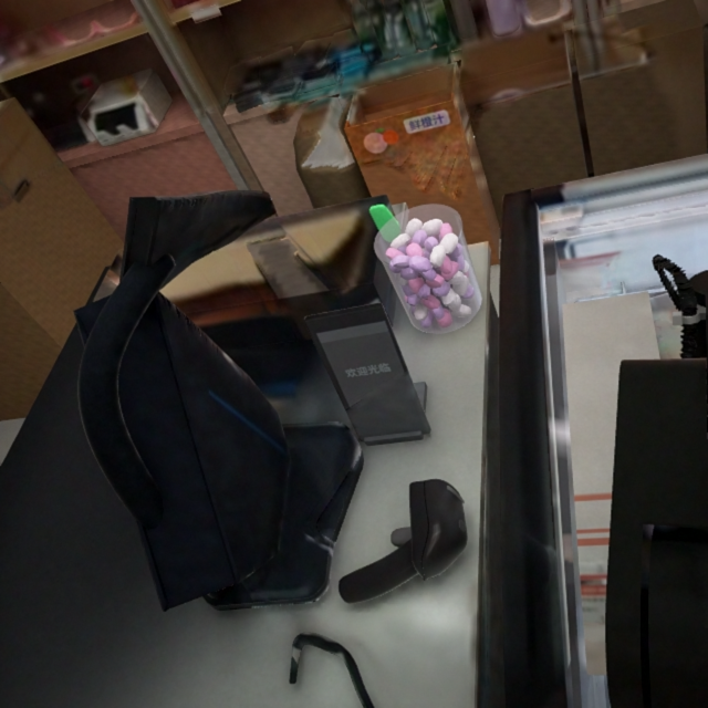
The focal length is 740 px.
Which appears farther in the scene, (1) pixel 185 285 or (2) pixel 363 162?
(2) pixel 363 162

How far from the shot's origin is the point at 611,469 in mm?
714

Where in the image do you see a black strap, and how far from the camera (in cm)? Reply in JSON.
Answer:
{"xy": [304, 638], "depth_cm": 69.1}

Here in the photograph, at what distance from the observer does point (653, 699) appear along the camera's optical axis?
0.223 metres

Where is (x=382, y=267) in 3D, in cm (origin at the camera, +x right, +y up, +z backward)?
(3.5, 10.8, -92.6)

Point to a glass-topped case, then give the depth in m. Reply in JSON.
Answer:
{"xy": [534, 658], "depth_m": 0.629}

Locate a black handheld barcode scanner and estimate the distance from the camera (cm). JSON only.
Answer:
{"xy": [441, 548], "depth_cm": 65.8}

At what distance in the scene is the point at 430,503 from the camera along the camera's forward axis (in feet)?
2.183

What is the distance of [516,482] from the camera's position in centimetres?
73.1

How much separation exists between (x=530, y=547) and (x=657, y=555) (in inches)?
18.70

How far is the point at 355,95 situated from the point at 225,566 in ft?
5.358

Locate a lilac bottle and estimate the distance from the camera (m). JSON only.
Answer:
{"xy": [501, 13], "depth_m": 1.965}

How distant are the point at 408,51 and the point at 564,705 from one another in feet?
6.198

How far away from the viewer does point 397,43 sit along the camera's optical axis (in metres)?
2.095

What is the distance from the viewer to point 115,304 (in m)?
0.568

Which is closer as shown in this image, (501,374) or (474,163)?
(501,374)

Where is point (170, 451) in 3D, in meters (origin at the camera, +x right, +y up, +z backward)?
(-0.159, -0.085, -0.645)

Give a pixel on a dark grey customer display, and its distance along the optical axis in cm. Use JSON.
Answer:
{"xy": [387, 396], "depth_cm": 77.7}

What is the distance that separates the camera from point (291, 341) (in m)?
0.986

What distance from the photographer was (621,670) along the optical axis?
223mm

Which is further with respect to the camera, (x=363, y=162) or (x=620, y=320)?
(x=363, y=162)

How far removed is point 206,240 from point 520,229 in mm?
511
